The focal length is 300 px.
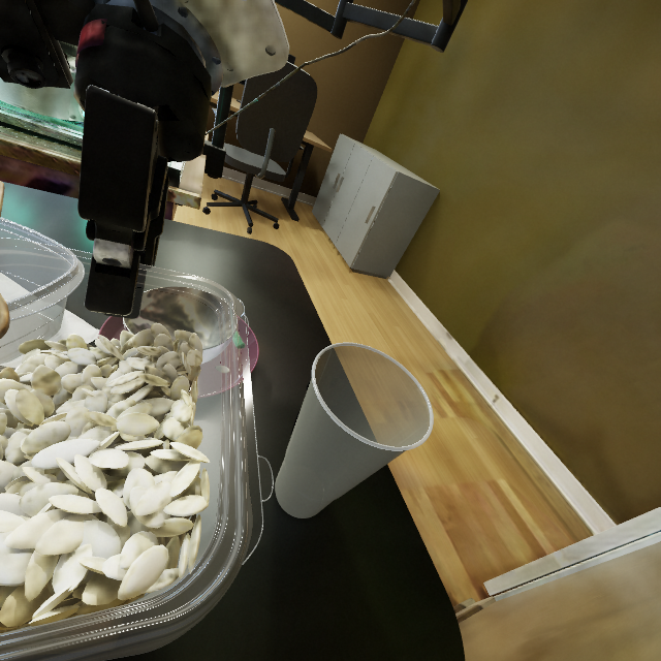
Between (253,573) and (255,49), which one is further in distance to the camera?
(253,573)

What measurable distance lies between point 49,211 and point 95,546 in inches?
25.26

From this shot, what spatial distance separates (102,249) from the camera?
0.160 meters

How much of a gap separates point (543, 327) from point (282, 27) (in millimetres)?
1924

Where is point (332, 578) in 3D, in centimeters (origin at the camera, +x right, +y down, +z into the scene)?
(0.1, 22.5, 27.4)

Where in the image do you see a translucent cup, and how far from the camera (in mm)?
(383, 401), 278 mm

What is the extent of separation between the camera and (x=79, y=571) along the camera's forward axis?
0.312 ft

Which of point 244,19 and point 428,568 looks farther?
point 428,568

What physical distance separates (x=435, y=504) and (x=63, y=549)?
1.359 metres

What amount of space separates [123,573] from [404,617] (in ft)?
0.935

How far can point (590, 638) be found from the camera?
1.000ft

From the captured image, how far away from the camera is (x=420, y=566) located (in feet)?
1.024

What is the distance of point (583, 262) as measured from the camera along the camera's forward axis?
154.4 cm

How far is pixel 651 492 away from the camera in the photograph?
4.166ft

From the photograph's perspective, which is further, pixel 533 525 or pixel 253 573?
pixel 533 525

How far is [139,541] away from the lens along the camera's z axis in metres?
0.107

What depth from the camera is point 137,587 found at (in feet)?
0.318

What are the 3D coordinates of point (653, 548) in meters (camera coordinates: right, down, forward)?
(0.629, 0.426, 0.590)
